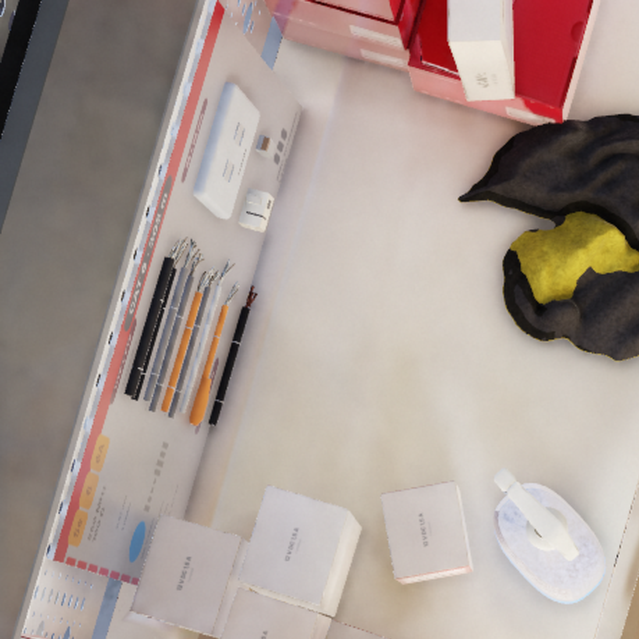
the small white box at (429, 546) depth from viewpoint = 2.09 m.
gripper opening for the small white box at (429, 546) = 0.06 m.
